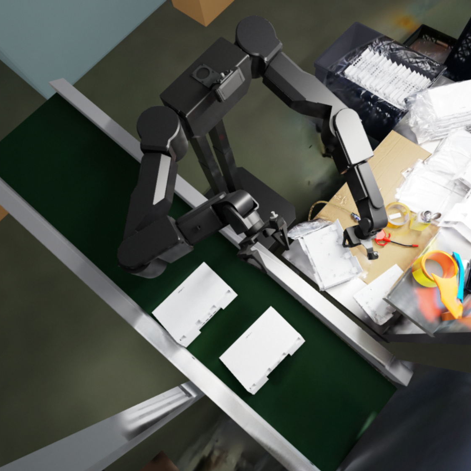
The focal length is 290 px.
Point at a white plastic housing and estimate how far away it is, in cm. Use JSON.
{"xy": [275, 335], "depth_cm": 88.8}
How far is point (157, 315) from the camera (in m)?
0.90
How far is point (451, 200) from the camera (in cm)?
120.8
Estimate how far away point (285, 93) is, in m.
0.89
